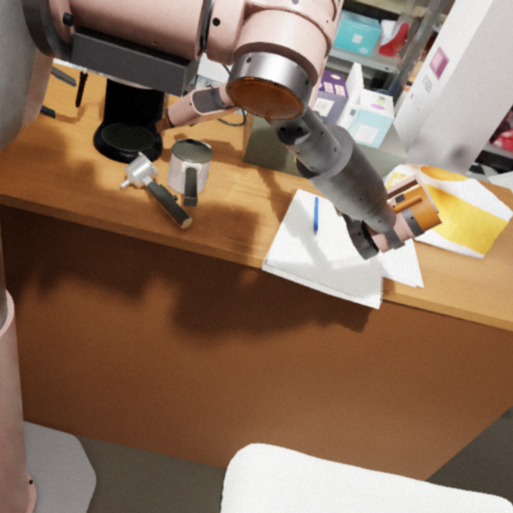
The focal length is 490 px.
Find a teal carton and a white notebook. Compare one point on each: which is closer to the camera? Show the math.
Teal carton: pixel (364, 40), depth ≈ 217.0 cm
White notebook: pixel (300, 246), depth ≈ 99.4 cm
Comparison: 99.4 < 217.0
Closer to the camera: white notebook
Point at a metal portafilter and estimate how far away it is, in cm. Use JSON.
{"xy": [137, 169], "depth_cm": 99.0}
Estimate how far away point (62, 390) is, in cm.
136.6
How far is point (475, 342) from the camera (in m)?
1.062
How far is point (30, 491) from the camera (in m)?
1.336
